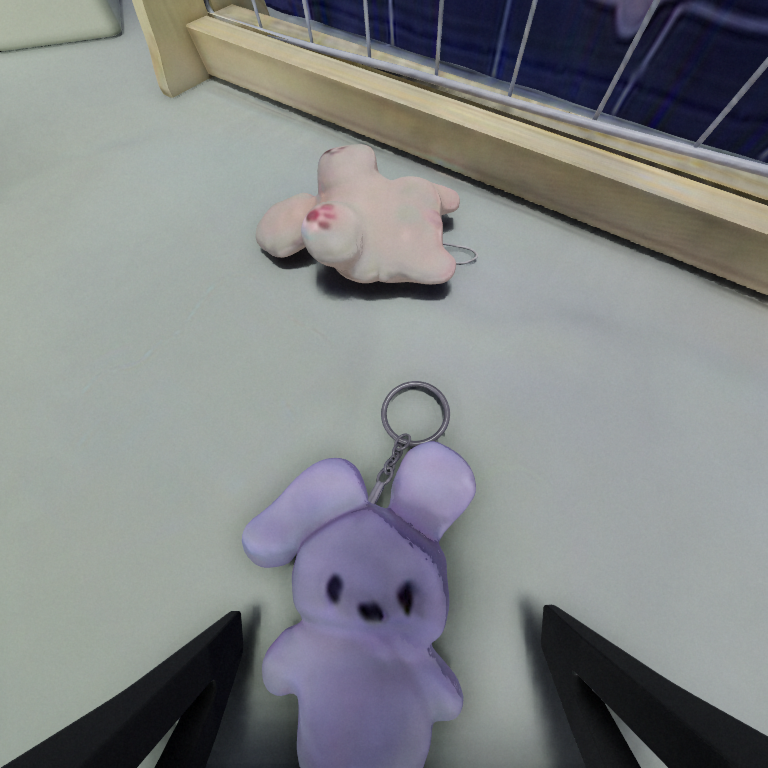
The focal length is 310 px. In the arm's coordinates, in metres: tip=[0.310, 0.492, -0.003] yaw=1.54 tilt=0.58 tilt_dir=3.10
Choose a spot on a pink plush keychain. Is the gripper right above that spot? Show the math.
Pink plush keychain: at (390, 213)
Spot straight below the gripper: (389, 615)
Error right in the picture ≈ 0.001 m
Error up in the picture ≈ 0.162 m
Picture right, in the arm's axes = (cos(yaw), sin(yaw)) = (cos(1.54), sin(1.54)) = (0.031, 1.000)
Picture up, in the arm's axes = (-sin(yaw), cos(yaw)) = (-1.000, 0.031)
Move = error right * picture right + error up * picture up = 0.001 * (0.031, 1.000) + 0.162 * (-1.000, 0.031) = (-0.162, 0.006) m
Target = tip + move = (0.310, 0.492) + (-0.162, 0.006) = (0.148, 0.498) m
Distance to move = sqrt((-0.162)^2 + 0.006^2) = 0.162 m
Lined up (within 0.02 m)? 0.162 >= 0.02, so no
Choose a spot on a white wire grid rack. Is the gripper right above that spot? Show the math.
White wire grid rack: at (451, 129)
Spot straight below the gripper: (389, 615)
Error right in the picture ≈ 0.039 m
Error up in the picture ≈ 0.242 m
Picture right, in the arm's axes = (cos(yaw), sin(yaw)) = (cos(1.54), sin(1.54)) = (0.031, 1.000)
Picture up, in the arm's axes = (-sin(yaw), cos(yaw)) = (-1.000, 0.031)
Move = error right * picture right + error up * picture up = 0.039 * (0.031, 1.000) + 0.242 * (-1.000, 0.031) = (-0.241, 0.047) m
Target = tip + move = (0.310, 0.492) + (-0.241, 0.047) = (0.069, 0.539) m
Distance to move = sqrt((-0.241)^2 + 0.047^2) = 0.246 m
Lined up (within 0.02 m)? 0.246 >= 0.02, so no
